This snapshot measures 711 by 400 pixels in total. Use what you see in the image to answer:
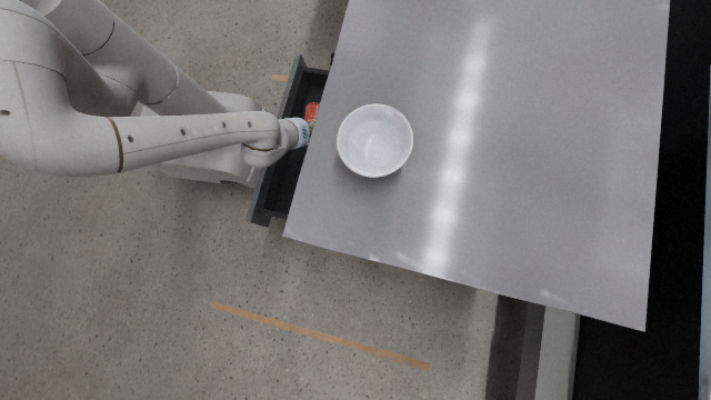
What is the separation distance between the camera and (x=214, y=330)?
1.46m

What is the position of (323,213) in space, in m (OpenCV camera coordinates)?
(-0.060, 0.026, 0.579)

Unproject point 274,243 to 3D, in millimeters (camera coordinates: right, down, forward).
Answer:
(-391, 213, 1493)

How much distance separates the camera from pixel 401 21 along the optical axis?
0.63 m

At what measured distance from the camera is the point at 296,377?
137.8cm

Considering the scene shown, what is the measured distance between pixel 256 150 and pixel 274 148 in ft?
0.17

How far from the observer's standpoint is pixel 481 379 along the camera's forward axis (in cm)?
128.6

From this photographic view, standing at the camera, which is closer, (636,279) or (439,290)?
(636,279)

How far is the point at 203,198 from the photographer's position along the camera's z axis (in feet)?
5.18

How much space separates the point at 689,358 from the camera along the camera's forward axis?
57.4 cm

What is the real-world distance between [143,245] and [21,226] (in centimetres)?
75.8

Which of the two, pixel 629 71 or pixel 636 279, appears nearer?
pixel 636 279

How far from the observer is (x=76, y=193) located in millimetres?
1677

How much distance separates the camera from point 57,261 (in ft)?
5.32

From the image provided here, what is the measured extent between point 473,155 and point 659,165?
1.730 feet

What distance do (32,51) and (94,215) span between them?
5.225 ft
